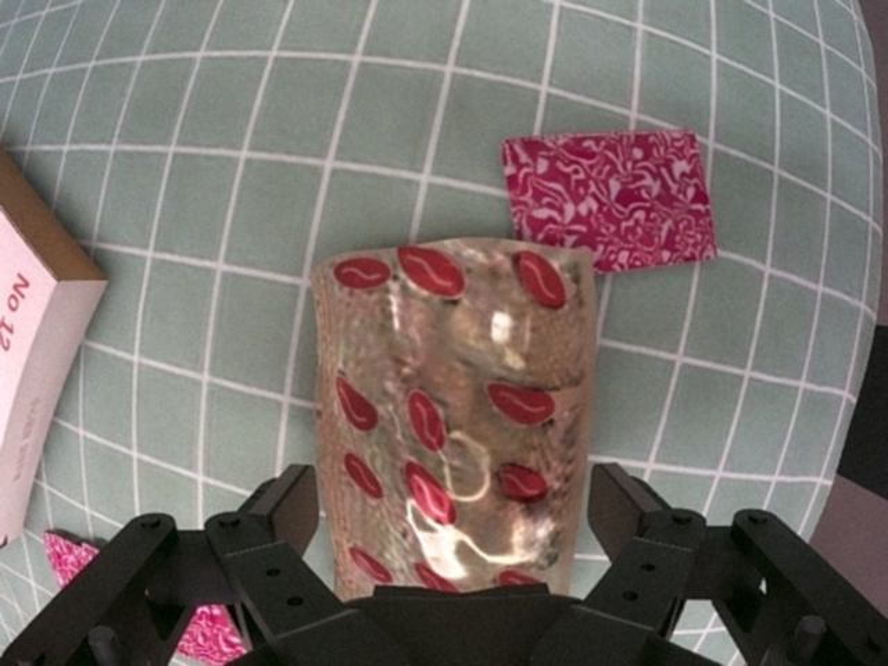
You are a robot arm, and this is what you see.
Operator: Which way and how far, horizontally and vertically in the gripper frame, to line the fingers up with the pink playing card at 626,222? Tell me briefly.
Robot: Go 6.8 cm to the right and 9.0 cm up.
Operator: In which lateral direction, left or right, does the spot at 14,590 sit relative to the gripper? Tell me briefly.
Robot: From what I can see, left.
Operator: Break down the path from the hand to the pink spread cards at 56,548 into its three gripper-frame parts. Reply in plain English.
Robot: Should be 23.5 cm to the left, 8.3 cm down and 3.4 cm forward.
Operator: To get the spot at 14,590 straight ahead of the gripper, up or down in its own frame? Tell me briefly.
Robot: The gripper should go down.
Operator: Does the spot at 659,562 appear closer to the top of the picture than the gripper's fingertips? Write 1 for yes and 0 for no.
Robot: 0.
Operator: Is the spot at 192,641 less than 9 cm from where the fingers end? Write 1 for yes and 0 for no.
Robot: 0
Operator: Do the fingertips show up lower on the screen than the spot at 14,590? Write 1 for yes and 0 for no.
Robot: 0.
